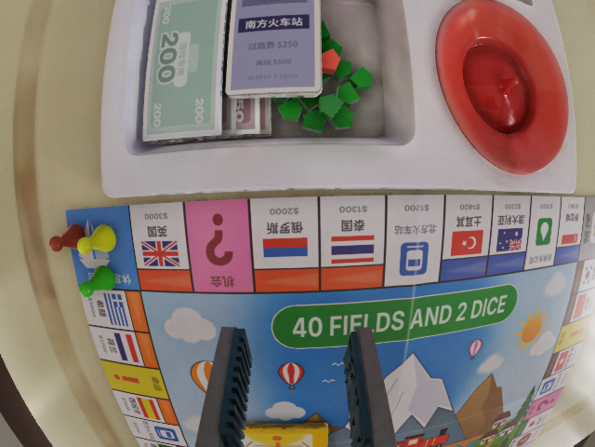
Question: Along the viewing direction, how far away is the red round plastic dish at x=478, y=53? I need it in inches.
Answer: It's 4.9 in away.

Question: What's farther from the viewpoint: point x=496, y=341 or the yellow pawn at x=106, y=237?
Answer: Point x=496, y=341, by depth.

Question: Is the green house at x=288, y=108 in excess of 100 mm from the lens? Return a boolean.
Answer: true

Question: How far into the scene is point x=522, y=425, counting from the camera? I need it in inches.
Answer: 7.6 in from the camera.

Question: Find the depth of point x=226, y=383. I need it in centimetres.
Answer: Looks like 8.2 cm.

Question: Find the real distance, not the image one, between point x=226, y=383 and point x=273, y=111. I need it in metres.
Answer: About 0.125 m.

